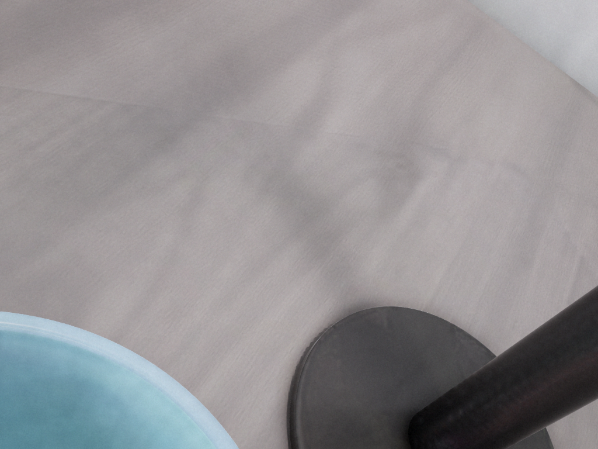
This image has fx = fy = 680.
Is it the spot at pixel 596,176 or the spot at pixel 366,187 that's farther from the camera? the spot at pixel 596,176
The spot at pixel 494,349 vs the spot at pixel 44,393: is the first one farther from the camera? yes
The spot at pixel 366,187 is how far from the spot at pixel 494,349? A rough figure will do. about 4in
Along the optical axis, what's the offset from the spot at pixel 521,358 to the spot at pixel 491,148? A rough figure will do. about 8in
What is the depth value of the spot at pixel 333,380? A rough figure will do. about 10in
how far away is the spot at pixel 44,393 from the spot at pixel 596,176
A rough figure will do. about 16in
